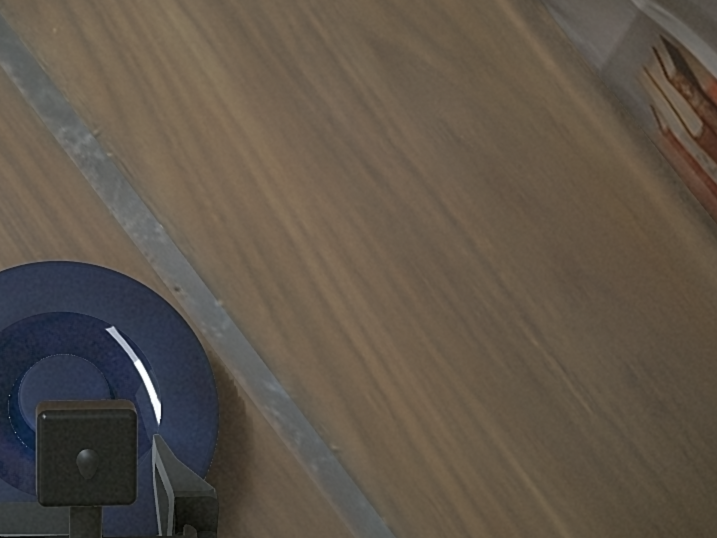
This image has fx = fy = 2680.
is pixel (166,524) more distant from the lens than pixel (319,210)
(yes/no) no
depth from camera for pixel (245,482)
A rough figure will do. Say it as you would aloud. one hundred thirty-eight centimetres
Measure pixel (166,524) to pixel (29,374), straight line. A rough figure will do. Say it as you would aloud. twelve centimetres
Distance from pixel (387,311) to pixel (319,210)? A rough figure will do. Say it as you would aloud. seven centimetres
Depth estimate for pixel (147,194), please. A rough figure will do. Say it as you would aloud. one hundred forty-three centimetres
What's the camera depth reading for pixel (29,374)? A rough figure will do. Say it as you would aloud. one hundred thirty-one centimetres
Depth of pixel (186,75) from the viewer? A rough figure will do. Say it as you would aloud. one hundred forty-six centimetres
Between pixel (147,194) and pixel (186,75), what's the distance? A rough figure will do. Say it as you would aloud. seven centimetres
